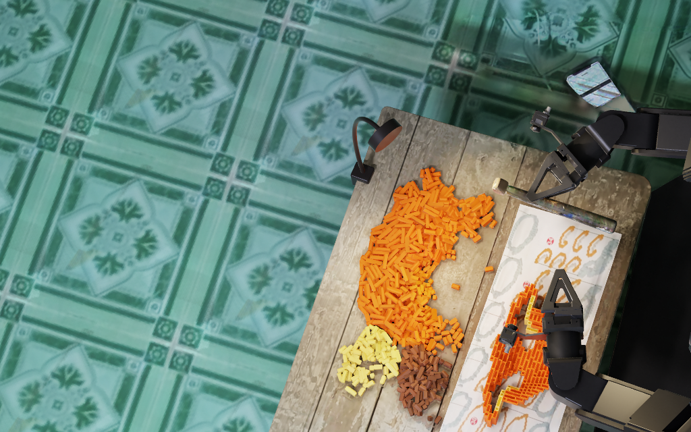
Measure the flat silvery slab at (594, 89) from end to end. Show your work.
Physical size ≈ 8.2 cm
Edge pixels: (580, 70), (604, 103)
Apparent size = √((604 - 580)² + (103 - 70)²) = 41 px
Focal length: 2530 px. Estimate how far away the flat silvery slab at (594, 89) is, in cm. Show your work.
Depth = focal length · physical size / apparent size = 2530 · 8.2 / 41 = 506.0 cm
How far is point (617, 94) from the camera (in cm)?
479.7
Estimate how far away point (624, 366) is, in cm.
436.7
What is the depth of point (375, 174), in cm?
442.9
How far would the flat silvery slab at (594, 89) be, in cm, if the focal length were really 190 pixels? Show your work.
Depth = focal length · physical size / apparent size = 190 · 8.2 / 41 = 38.0 cm
